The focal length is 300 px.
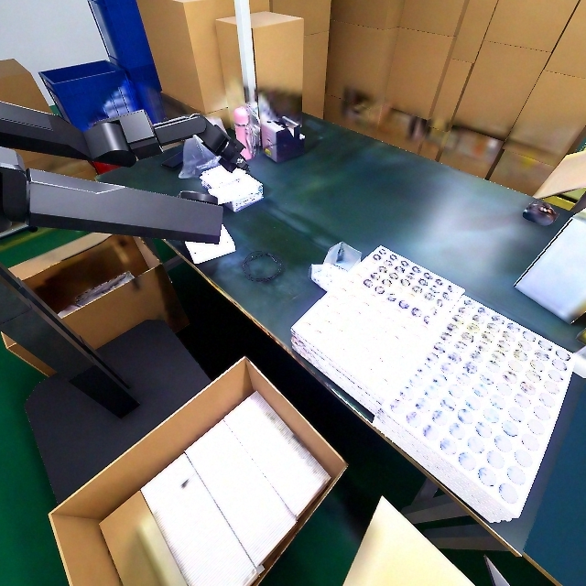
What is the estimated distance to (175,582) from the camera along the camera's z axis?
2.470 ft

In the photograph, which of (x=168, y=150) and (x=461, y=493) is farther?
(x=168, y=150)

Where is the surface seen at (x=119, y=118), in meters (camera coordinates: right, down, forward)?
(-0.499, -0.501, 0.866)

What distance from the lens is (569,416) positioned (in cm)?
68.9

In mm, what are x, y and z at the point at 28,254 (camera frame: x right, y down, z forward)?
(-1852, -273, 2112)

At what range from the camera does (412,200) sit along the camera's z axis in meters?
1.240

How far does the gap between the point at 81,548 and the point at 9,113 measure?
1.016 metres

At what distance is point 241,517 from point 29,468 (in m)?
1.066

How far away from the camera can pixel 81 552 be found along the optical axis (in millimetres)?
708

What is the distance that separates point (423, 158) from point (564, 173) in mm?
602

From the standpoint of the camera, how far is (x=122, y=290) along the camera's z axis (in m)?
1.299

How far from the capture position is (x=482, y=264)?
3.289 ft

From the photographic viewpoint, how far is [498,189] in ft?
4.240

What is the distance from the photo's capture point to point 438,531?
1.018m

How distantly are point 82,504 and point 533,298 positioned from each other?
53.67 inches

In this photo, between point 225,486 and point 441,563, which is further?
point 225,486

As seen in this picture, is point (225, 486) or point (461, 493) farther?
point (225, 486)
